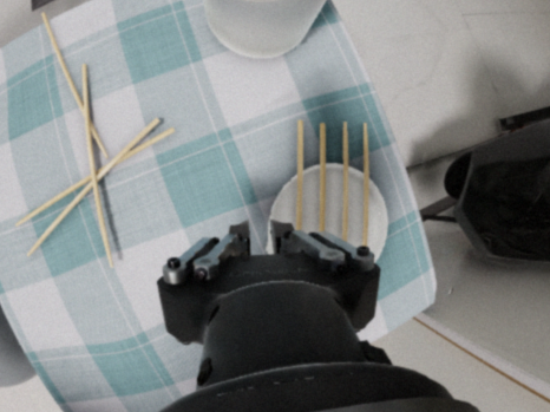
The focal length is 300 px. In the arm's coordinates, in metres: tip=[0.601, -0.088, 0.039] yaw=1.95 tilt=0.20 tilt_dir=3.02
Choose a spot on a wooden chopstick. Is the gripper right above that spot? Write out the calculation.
Wooden chopstick: pixel (102, 222)
Spot straight below the gripper: (252, 217)
Gap right in the picture ≈ -0.136 m
Gap up in the picture ≈ 0.001 m
Picture right, in the arm's axes = (cos(yaw), sin(yaw)) = (cos(1.95), sin(1.95)) = (-0.370, 0.929)
Picture up, in the arm's axes = (-sin(yaw), cos(yaw)) = (-0.929, -0.370)
Move = gap right · picture right + gap up · picture up = -0.136 · (-0.370, 0.929) + 0.001 · (-0.929, -0.370) = (0.049, -0.127) m
Target = tip + move = (0.601, -0.088) + (0.049, -0.127) = (0.650, -0.215) m
Length of the move = √(0.049² + (-0.127)²) = 0.136 m
Lined up (within 0.02 m)? 0.136 ≥ 0.02, so no
